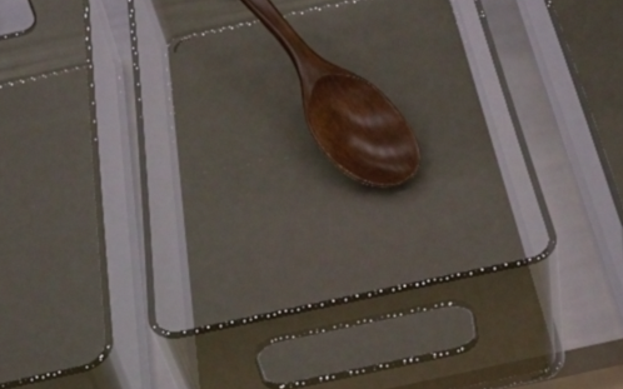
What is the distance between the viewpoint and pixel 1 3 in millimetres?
863

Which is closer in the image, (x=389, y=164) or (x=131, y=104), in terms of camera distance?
(x=389, y=164)

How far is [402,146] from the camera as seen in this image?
729mm

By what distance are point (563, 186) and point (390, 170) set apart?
78 millimetres

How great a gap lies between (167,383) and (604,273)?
0.19 m

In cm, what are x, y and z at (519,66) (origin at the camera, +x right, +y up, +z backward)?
(10.0, 6.1, -76.2)

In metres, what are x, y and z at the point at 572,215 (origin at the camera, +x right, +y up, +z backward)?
(0.113, -0.009, -0.693)

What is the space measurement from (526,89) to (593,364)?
0.15 m

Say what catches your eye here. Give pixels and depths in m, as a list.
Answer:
- brown wooden spoon (349, 115): 0.736 m

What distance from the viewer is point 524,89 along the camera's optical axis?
751 millimetres

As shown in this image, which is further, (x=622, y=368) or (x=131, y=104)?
(x=131, y=104)

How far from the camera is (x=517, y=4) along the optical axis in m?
0.79

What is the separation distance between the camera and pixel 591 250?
0.68 m

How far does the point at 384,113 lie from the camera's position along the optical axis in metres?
0.74

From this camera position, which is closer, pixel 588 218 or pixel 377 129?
pixel 588 218

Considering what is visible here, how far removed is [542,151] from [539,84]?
4.4 centimetres

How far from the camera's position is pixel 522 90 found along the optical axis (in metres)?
0.75

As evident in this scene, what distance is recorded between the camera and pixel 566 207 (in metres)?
0.70
